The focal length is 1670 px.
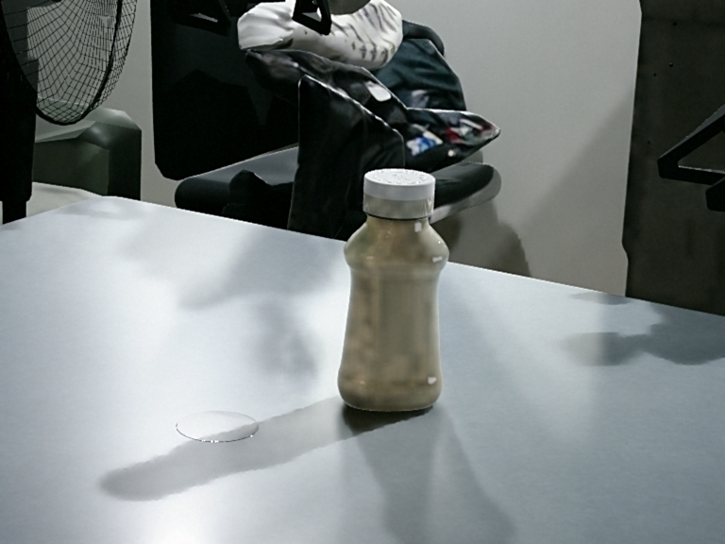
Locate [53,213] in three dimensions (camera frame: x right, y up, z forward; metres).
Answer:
(-0.254, 0.048, 1.368)

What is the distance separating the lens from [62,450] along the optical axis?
2.958 feet

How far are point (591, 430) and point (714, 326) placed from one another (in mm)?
228

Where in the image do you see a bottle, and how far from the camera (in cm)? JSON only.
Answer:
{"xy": [402, 305], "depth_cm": 95.2}

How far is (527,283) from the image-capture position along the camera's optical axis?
4.034 ft

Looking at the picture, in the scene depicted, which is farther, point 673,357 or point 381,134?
point 381,134

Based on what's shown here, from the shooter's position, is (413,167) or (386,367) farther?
(413,167)

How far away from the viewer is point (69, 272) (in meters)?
1.214

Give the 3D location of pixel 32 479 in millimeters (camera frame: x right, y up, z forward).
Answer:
(-171, -107, 863)

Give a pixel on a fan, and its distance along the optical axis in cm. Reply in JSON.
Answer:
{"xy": [62, 61], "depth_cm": 227.1}

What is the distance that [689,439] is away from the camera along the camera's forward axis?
0.949 meters

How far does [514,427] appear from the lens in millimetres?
957

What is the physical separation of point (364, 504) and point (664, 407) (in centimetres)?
23.5

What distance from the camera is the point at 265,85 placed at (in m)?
2.793

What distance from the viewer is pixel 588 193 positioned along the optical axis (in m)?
3.173

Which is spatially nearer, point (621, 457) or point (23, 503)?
point (23, 503)

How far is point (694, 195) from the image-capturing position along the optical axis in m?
1.851

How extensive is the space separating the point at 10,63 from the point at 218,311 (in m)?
1.074

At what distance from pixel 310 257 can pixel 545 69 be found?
1965mm
